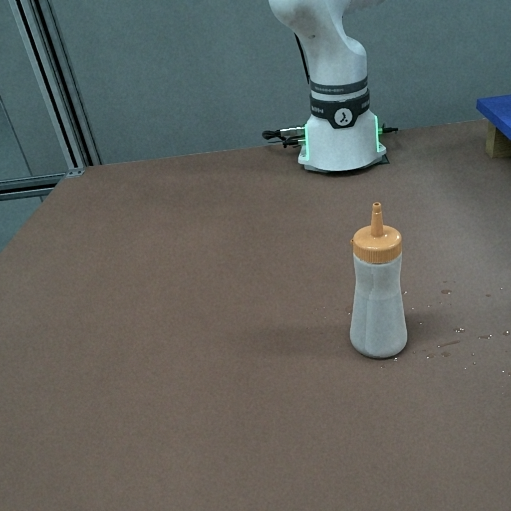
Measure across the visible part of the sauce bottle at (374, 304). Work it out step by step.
True size ≈ 5.7 cm
Edges: (353, 305), (402, 304)
Size in the image = √((402 − 353)² + (305 − 304)²) = 49 px
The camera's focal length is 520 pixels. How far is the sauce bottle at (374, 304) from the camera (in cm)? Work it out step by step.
Distance = focal length × true size ÷ size in the image = 520 × 5.7 ÷ 49 = 60.5 cm
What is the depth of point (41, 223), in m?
1.08
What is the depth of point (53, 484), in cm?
55.0
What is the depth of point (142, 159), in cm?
196.2
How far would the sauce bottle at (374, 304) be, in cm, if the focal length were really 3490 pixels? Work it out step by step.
Distance = focal length × true size ÷ size in the image = 3490 × 5.7 ÷ 49 = 406.0 cm
